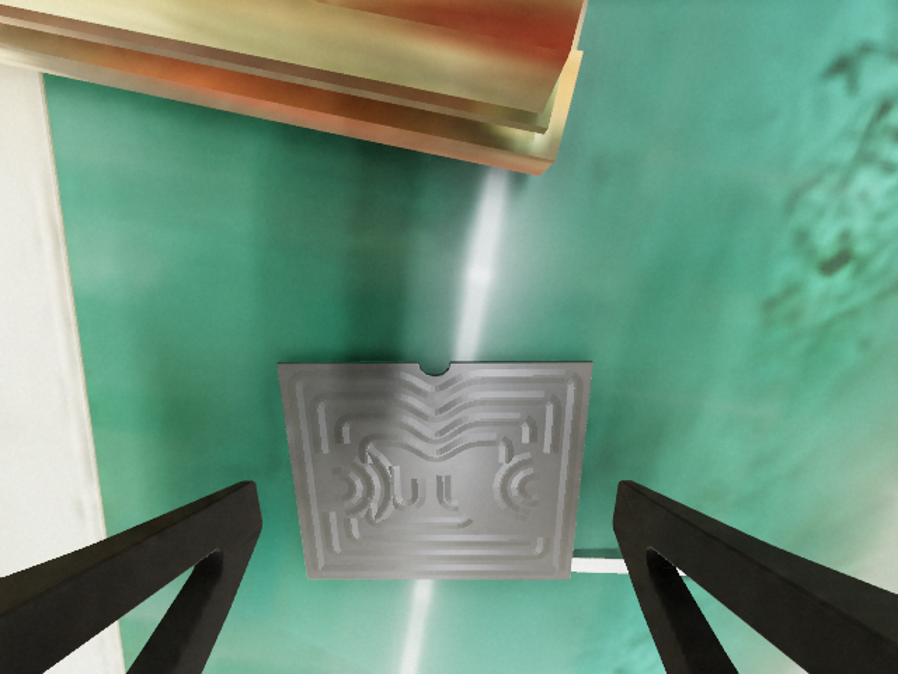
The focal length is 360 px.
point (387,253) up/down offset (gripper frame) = up: 5.9 cm
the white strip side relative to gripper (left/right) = right
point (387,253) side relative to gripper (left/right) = left
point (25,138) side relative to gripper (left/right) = left
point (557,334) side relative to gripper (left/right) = right
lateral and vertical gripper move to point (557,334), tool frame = right: 3.0 cm, up: 3.9 cm
